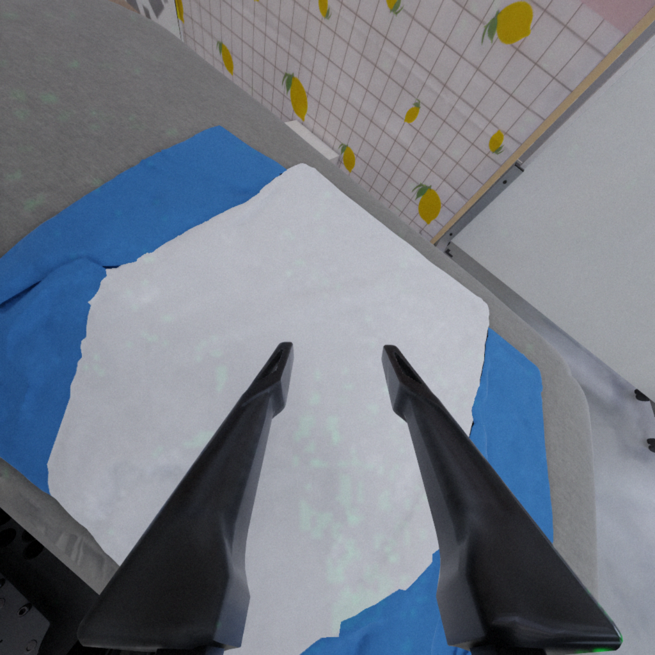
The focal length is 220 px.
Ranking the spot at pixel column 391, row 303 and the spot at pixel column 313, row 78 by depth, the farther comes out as the spot at pixel column 313, row 78.
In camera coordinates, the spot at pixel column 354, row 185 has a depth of 37cm.
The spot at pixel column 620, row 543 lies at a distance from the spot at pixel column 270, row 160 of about 132cm.
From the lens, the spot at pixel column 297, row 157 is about 33cm away.
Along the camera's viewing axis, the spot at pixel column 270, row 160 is 29cm out.
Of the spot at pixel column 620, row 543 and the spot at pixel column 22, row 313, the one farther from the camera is the spot at pixel column 620, row 543.
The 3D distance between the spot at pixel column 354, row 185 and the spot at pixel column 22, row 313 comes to 40cm.
